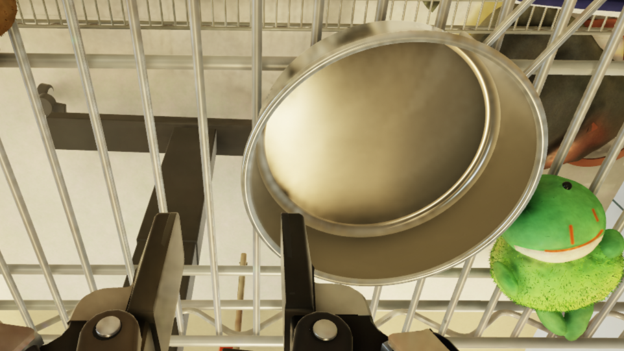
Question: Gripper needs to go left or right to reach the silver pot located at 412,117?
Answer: right

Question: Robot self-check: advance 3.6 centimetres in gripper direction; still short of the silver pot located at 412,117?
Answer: yes

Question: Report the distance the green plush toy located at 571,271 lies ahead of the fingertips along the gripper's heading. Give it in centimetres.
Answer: 2.0 centimetres

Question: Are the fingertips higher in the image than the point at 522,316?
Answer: yes

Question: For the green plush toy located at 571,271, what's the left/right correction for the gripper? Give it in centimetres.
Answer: right 12.7 centimetres

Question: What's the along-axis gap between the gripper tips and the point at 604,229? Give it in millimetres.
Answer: 25 millimetres

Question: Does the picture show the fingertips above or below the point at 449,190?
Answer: below

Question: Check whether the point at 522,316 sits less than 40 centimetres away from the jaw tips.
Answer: yes

